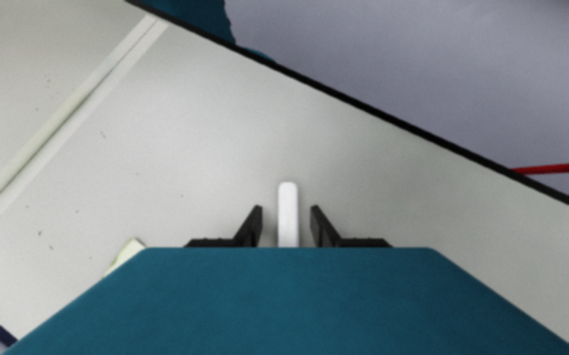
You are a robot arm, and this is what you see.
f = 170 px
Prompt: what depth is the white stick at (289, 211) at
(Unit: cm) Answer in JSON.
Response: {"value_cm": 17.1}

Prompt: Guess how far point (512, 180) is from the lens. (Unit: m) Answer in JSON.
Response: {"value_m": 0.184}

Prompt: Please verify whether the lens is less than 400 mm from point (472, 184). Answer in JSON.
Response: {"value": true}

